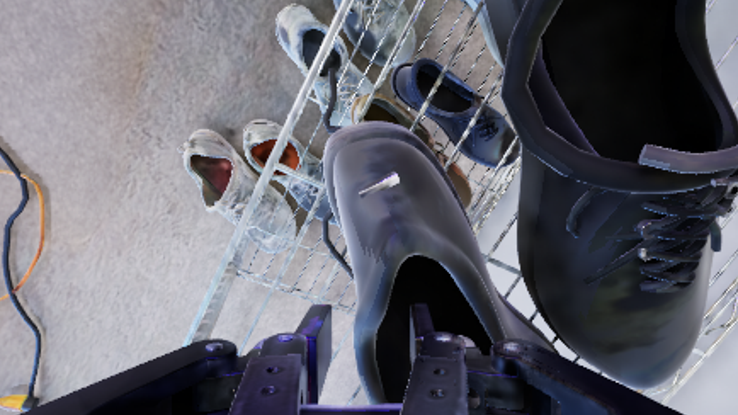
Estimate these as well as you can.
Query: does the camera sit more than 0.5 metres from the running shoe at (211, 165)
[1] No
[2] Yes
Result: [2]
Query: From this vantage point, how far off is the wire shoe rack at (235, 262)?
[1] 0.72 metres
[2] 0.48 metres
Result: [1]
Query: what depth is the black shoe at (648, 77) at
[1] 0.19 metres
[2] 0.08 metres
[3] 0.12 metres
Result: [1]
